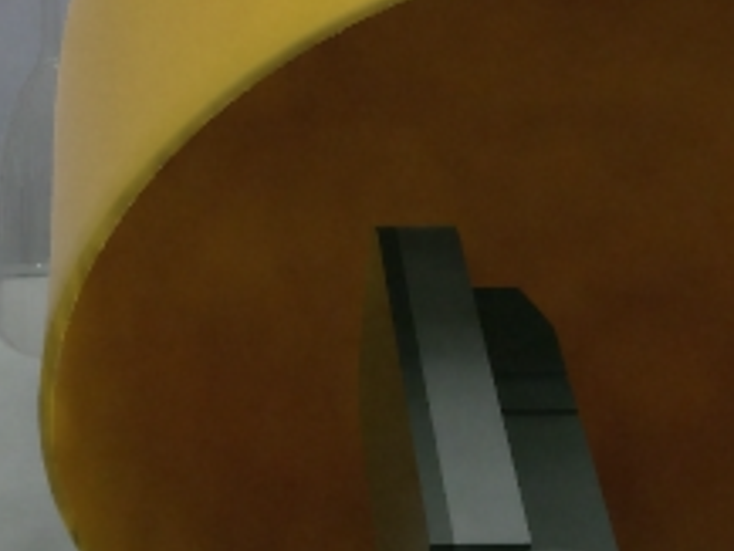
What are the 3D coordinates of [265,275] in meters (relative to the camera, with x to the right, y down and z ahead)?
(-0.012, 0.000, 0.190)

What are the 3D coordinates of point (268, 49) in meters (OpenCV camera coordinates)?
(-0.006, -0.015, 0.105)

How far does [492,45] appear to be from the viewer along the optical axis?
0.208m

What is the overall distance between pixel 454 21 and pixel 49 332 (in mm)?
106

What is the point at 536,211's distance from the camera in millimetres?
199

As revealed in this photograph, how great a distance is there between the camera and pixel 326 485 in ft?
0.560

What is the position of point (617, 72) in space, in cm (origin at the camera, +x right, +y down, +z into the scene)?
(3.0, -2.4, 19.8)

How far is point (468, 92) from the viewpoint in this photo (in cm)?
20.7

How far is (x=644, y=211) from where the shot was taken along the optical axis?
0.191m

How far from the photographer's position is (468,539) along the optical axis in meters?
0.108

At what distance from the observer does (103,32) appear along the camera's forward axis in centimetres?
13.1

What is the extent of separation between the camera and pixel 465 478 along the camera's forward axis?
4.41 inches

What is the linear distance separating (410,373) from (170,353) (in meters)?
0.054

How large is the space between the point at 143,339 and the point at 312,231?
0.127 ft

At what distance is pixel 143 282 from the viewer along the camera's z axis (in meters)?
0.171
